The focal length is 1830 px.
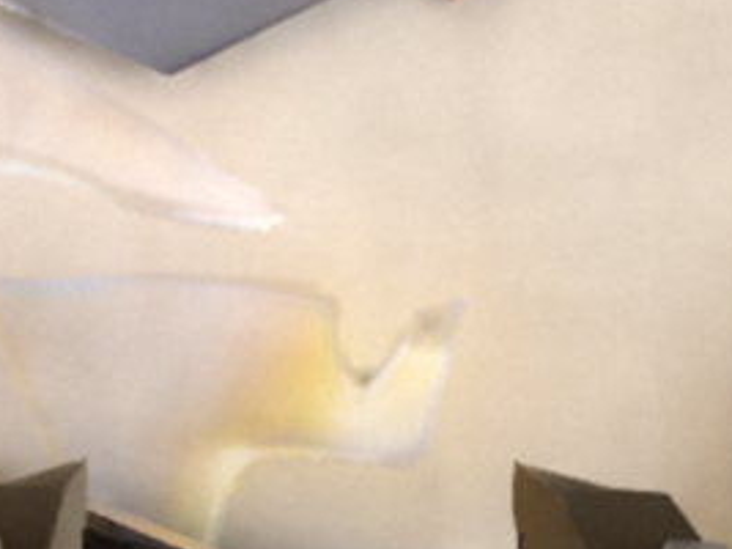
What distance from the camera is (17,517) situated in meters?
0.187

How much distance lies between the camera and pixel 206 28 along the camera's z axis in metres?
0.279

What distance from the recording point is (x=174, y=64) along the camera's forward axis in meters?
0.282

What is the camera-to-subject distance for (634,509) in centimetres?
19.7

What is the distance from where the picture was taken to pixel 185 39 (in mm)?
279

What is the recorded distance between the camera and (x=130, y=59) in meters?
0.278
